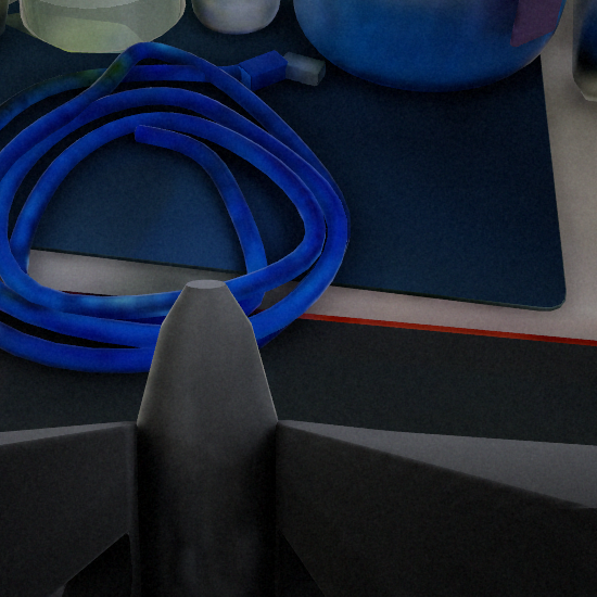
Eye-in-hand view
| camera range to the blue cable coil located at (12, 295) | 277 millimetres |
| lateral move to align with the blue cable coil | 73 millimetres to the left |
